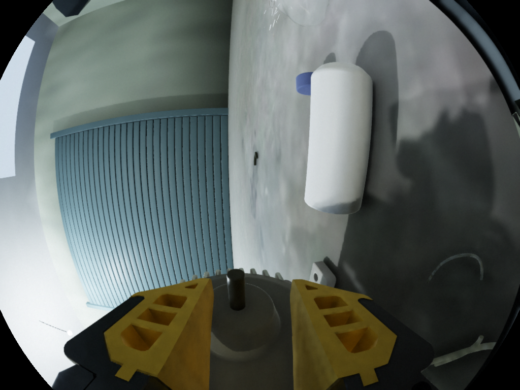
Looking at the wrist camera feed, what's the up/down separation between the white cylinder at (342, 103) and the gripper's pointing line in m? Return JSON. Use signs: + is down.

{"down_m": -0.086}

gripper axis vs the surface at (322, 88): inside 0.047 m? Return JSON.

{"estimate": false}

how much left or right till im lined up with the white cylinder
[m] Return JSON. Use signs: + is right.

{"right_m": 0.052}

